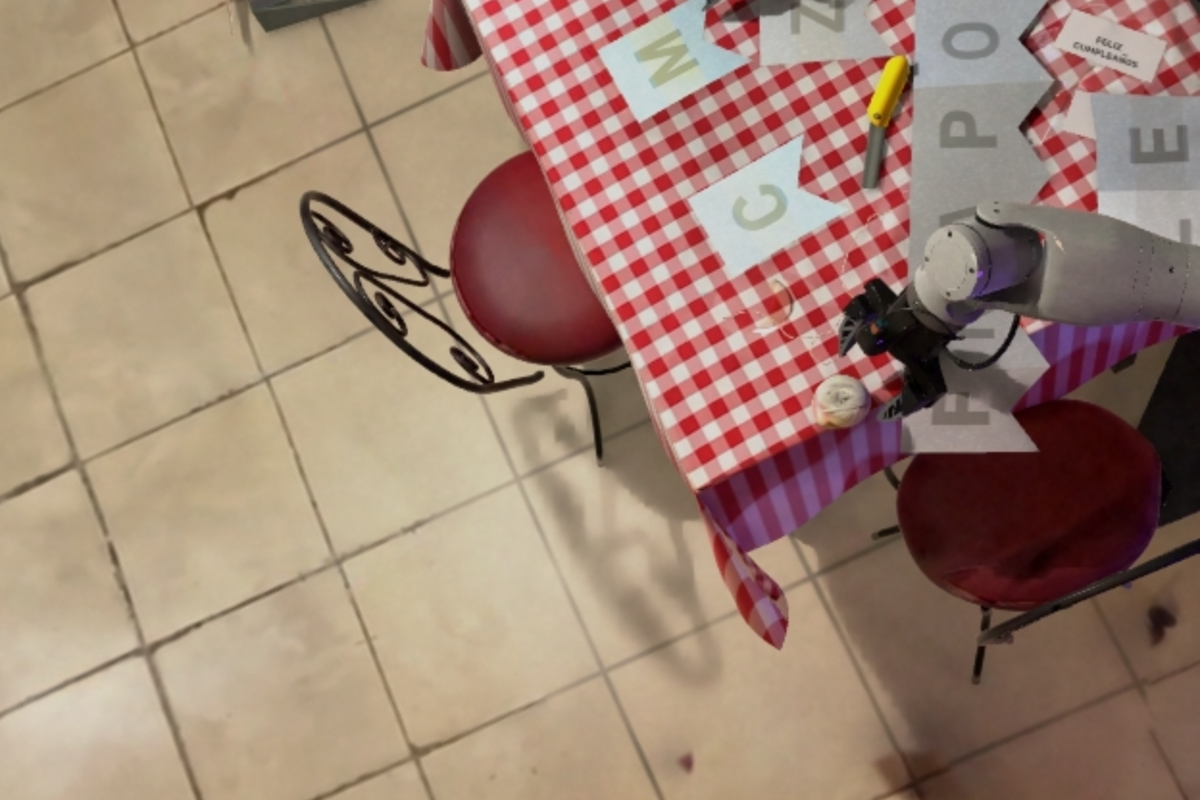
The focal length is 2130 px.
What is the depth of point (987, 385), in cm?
242.2
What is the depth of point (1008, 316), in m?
2.427
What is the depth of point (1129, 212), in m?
2.427
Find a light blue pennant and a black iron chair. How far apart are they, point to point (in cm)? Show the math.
Light blue pennant: pixel (741, 218), depth ≈ 252.6 cm
Black iron chair: pixel (531, 291), depth ≈ 284.2 cm
Difference in the image plane ≈ 24.6 cm
Depth difference = 284.2 - 252.6 = 31.6 cm
Distance = √(difference in the image plane² + depth difference²) = √(24.6² + 31.6²) = 40.0 cm
